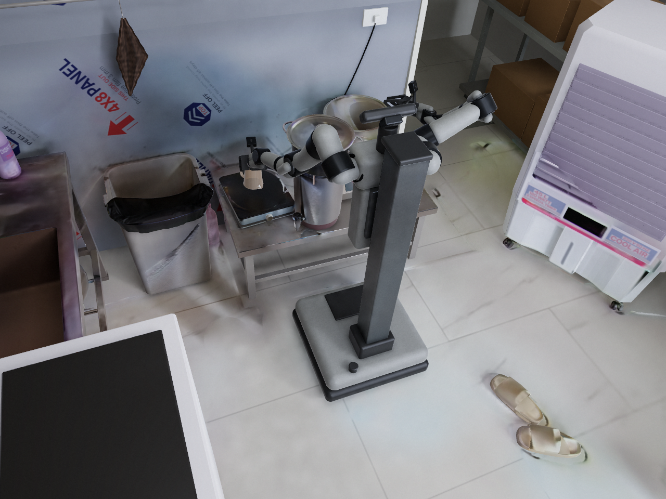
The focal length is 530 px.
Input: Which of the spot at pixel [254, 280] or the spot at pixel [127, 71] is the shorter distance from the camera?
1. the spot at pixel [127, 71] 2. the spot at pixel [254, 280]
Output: 1
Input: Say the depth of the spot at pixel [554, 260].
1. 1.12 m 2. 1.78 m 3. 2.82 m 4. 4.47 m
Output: 3
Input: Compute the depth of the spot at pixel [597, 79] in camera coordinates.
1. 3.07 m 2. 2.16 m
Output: 2
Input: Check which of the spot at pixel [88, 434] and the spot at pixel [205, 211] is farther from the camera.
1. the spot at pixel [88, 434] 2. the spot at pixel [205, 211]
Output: 2
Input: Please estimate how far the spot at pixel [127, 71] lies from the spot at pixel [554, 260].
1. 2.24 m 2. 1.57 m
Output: 1
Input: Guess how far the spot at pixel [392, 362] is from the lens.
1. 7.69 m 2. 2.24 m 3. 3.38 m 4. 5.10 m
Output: 2
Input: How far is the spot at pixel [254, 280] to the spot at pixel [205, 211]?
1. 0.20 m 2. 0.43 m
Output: 2
